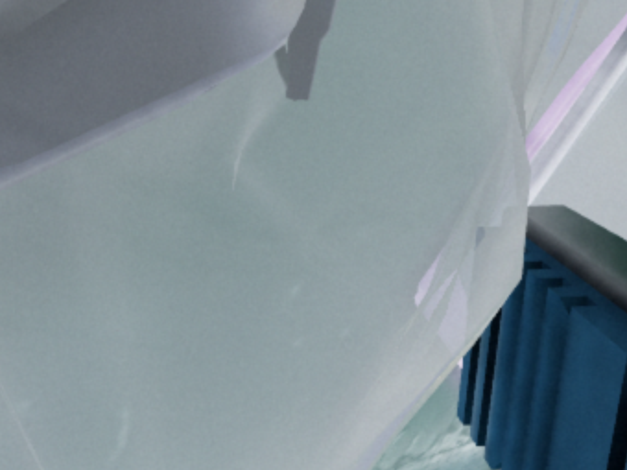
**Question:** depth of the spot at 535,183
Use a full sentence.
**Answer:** From the viewpoint of this photo, the spot at 535,183 is 29.9cm away.

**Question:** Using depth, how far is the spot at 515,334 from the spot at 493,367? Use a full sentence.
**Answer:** A straight line from the spot at 515,334 to the spot at 493,367 would be 0.7cm long.

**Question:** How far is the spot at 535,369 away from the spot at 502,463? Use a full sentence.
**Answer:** The real-world distance between the spot at 535,369 and the spot at 502,463 is approximately 1.1cm.

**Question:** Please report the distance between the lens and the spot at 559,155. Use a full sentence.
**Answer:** From the viewpoint of this photo, the spot at 559,155 is 30.4cm away.

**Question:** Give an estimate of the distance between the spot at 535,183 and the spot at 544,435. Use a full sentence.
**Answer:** A straight line from the spot at 535,183 to the spot at 544,435 would be 23.9cm long.

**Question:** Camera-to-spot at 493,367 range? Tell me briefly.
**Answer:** The spot at 493,367 lies at roughly 8.1cm from the camera.

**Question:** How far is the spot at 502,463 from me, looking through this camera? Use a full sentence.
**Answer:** Looking through the camera, the spot at 502,463 is about 7.7cm away.

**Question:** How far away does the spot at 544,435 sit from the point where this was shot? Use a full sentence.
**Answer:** In this image, the depth of the spot at 544,435 is roughly 6.9cm.

